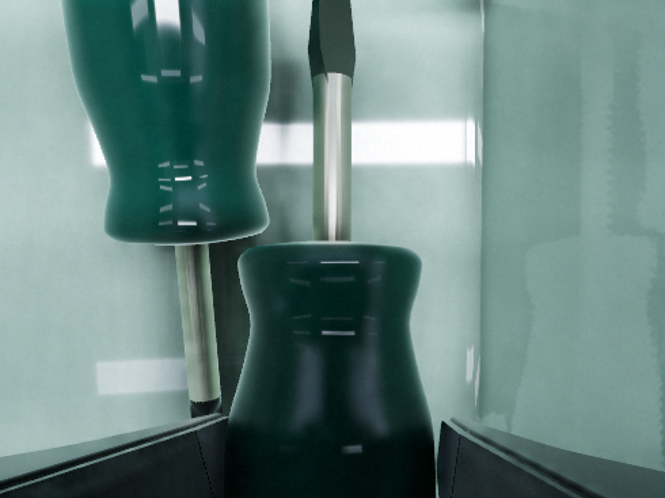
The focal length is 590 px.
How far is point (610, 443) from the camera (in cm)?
9.1
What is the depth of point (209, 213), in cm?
9.8
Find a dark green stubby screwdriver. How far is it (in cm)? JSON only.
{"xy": [358, 443], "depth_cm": 7.7}
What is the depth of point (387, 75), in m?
0.128
